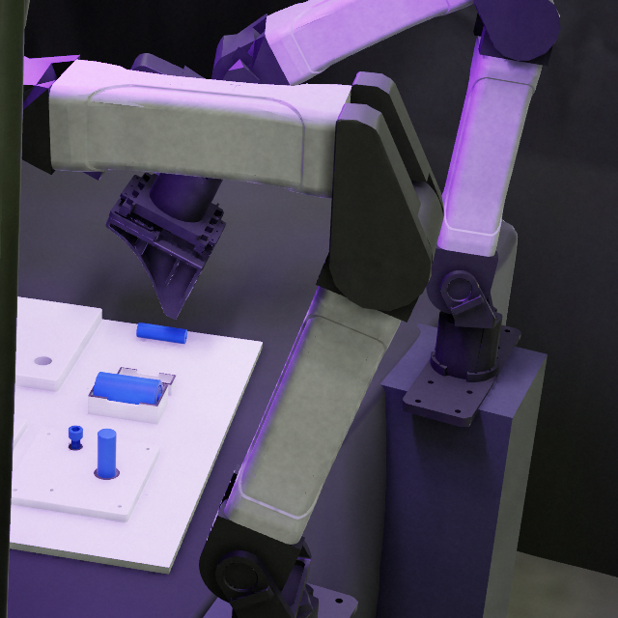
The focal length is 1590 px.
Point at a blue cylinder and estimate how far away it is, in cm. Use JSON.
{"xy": [145, 329], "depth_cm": 157.8}
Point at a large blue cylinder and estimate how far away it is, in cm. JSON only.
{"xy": [137, 389], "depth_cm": 144.3}
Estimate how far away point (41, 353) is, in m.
1.519
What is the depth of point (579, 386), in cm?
245.9
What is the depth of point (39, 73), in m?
0.995
